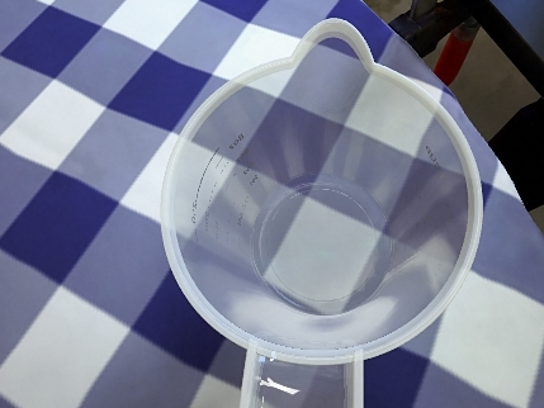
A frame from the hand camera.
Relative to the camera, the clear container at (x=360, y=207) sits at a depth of 17 centimetres.
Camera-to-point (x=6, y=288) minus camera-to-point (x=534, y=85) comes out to 3 centimetres.
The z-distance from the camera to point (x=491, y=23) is 17 centimetres.
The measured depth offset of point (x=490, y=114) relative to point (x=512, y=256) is 77 centimetres.
